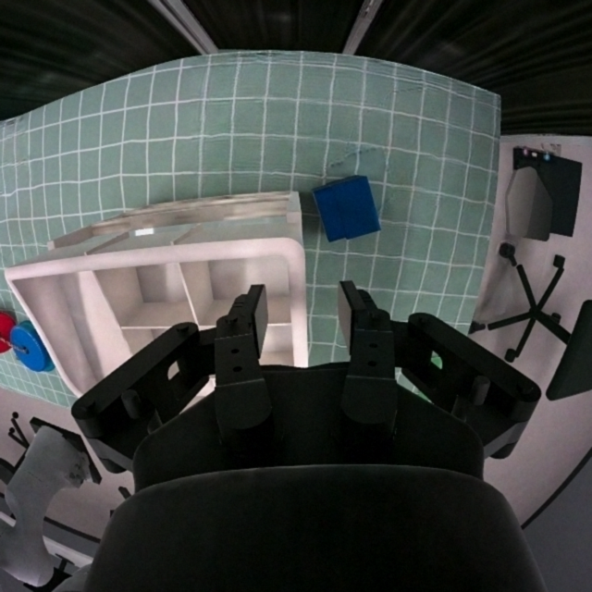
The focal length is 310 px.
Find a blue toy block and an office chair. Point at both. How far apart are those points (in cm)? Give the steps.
Blue toy block: at (353, 218), depth ≈ 31.9 cm
Office chair: at (573, 360), depth ≈ 79.3 cm
Offset in the image plane ≈ 101.7 cm
Depth offset = 79.3 - 31.9 = 47.4 cm
Straight-line distance = sqrt(offset in the image plane^2 + depth offset^2) = sqrt(101.7^2 + 47.4^2) = 112.2 cm
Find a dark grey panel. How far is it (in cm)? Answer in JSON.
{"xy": [533, 213], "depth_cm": 103.2}
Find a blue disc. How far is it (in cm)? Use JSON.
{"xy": [38, 363], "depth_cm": 44.6}
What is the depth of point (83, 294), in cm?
21.3
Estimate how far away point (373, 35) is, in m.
0.574
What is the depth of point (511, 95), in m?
0.535
